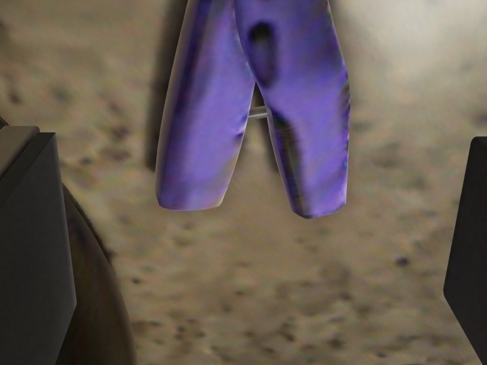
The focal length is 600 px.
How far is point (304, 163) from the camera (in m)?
0.11
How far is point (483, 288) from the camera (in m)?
0.07
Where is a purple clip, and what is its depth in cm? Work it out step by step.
Pixel: (202, 111)
Edge pixels: (166, 94), (350, 104)
Size in the image = √((350 - 166)² + (104 - 94)²) = 184 px
Real size ≈ 3.3 cm
Depth = focal length · real size / size in the image = 600 · 3.3 / 184 = 10.8 cm
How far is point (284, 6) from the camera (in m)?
0.09
